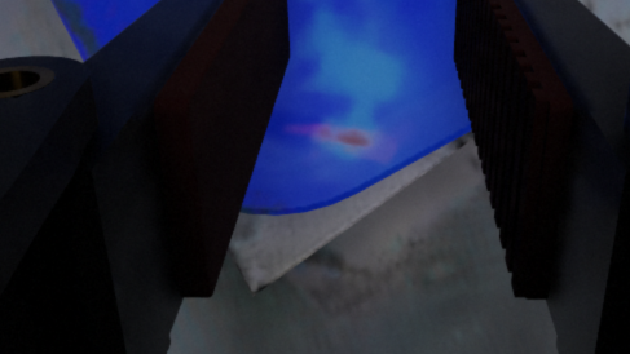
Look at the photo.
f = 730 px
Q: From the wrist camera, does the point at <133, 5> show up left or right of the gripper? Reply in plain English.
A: Hmm, left.
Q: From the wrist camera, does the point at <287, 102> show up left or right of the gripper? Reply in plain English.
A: Hmm, left.
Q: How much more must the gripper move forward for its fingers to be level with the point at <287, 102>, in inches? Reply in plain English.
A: 0.3 in from the fingertips.
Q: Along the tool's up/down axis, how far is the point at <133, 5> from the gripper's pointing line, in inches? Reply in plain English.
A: Jog 0.2 in down.
